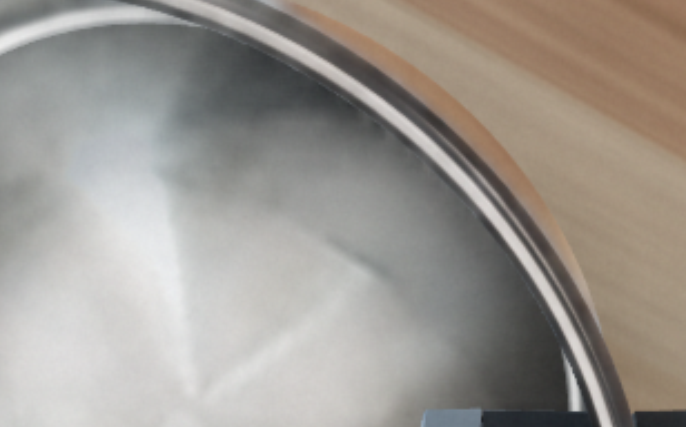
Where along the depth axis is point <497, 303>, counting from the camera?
4.5 inches
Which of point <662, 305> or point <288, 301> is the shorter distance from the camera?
point <288, 301>
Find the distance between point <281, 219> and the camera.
4.6 inches
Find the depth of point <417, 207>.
4.4 inches
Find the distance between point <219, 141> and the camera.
4.6 inches
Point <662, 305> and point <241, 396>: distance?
2.9 inches
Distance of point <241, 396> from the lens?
4.9 inches
